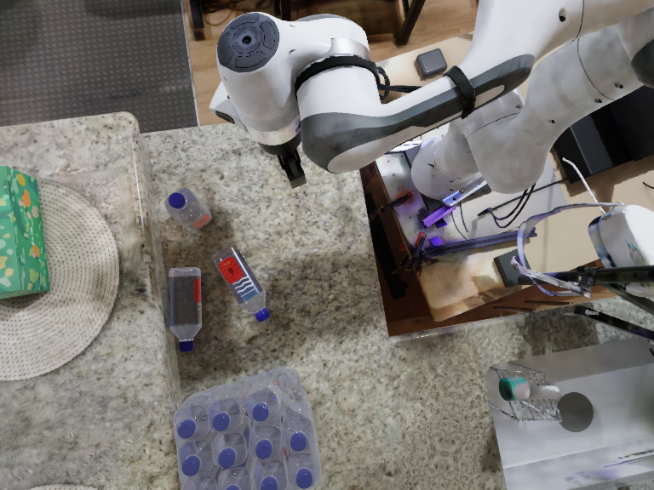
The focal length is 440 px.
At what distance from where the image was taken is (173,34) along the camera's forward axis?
1936 millimetres

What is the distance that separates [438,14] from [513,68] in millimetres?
1865

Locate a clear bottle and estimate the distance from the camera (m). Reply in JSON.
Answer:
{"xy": [202, 216], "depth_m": 0.926}

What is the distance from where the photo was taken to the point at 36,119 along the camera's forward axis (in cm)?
185.1

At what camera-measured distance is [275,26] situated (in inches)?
17.99

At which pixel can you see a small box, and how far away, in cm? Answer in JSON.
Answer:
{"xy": [438, 65], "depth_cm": 119.0}

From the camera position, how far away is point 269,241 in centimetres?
101.5

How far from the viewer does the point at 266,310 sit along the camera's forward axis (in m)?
0.960

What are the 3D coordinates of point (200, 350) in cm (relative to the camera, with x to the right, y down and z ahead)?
(-28.2, 23.6, 97.8)

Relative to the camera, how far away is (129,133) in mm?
900

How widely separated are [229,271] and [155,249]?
166mm

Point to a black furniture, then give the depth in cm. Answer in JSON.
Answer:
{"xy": [410, 24], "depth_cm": 185.3}

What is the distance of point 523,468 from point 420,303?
0.791 m

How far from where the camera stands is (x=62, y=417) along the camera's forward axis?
32.74 inches

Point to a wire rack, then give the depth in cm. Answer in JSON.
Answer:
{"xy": [554, 420], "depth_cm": 105.4}

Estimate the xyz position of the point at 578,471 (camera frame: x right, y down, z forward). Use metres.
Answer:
(0.649, 0.585, 1.132)

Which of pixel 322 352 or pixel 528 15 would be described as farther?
pixel 322 352

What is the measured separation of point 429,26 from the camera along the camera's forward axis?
2031mm

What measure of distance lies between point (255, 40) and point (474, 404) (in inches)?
35.55

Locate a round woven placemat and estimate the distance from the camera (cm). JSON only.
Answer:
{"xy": [74, 270], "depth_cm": 85.9}

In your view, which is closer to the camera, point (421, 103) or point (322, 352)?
point (421, 103)
